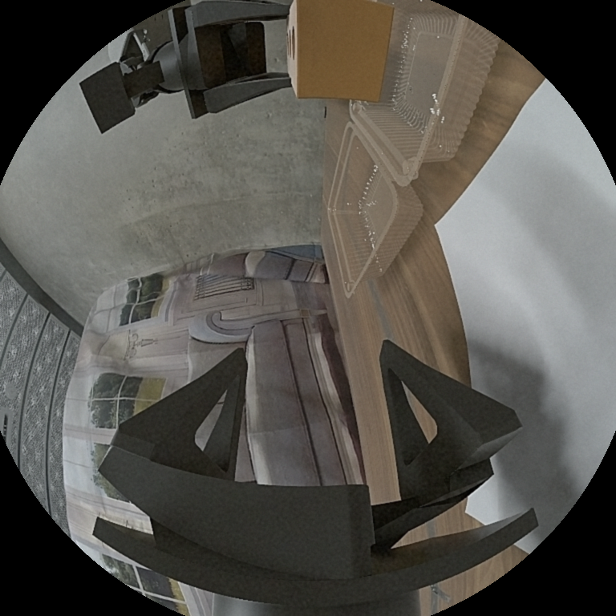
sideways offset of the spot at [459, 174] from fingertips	9 cm right
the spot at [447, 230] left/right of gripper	right
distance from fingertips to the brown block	14 cm
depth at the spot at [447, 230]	13 cm
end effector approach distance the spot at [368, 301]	19 cm
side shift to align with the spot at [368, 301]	9 cm right
